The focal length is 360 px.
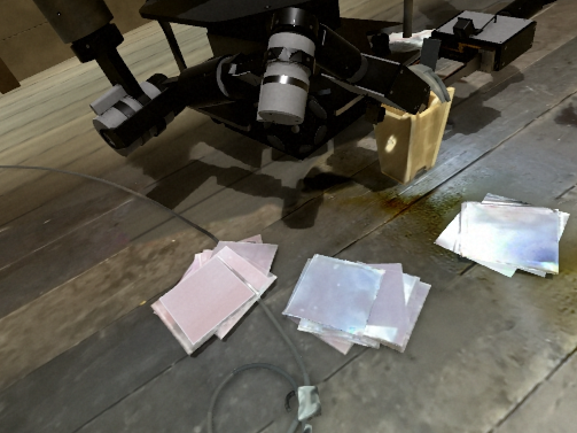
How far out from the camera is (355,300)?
1.736ft

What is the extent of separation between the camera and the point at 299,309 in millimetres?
535

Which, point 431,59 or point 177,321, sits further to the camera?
point 431,59

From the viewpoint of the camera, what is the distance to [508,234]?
0.561m

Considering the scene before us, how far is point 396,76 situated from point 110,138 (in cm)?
45.7

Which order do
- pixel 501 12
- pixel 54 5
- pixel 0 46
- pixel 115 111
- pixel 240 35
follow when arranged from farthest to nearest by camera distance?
pixel 0 46 > pixel 240 35 > pixel 501 12 > pixel 115 111 > pixel 54 5

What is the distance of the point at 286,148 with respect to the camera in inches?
32.04

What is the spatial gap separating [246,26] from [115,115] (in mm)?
408

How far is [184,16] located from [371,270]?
1.769ft

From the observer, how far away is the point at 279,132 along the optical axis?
0.784 meters

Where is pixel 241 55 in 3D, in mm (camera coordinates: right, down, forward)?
(-64, -214, 498)

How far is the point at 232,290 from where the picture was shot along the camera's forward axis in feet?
1.893

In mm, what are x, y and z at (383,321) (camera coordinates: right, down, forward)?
(133, 147, 504)

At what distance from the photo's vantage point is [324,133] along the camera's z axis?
78.0 centimetres

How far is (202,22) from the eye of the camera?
0.605m

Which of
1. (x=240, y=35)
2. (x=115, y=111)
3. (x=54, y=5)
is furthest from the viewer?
(x=240, y=35)

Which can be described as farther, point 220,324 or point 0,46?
point 0,46

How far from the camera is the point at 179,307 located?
0.572 metres

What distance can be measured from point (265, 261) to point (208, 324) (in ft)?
0.473

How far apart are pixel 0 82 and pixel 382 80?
6.241ft

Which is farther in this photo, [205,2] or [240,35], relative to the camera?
[240,35]

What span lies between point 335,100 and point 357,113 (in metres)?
0.211

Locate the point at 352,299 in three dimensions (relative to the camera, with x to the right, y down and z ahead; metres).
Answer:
(0.094, 0.123, 0.531)
